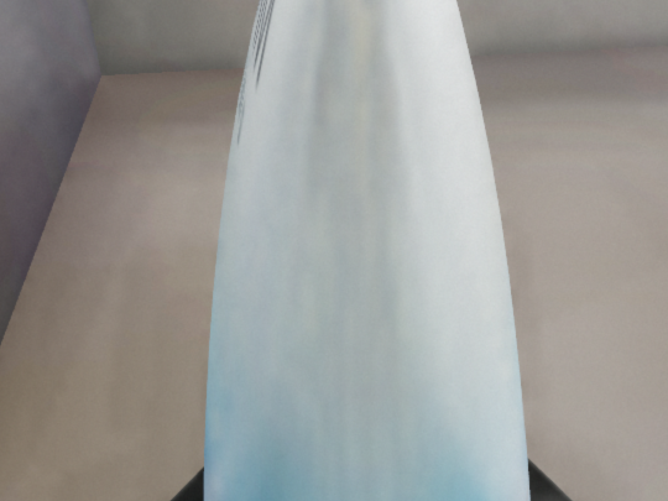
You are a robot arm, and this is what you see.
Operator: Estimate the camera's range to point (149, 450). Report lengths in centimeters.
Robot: 19.2 centimeters
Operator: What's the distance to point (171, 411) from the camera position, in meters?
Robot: 0.201 meters
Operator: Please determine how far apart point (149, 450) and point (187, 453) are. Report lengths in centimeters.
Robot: 0.8 centimeters
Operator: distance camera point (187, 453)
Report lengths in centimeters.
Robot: 19.1 centimeters
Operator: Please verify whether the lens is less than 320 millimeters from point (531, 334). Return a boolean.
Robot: true
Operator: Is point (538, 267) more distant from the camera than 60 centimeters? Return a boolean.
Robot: false
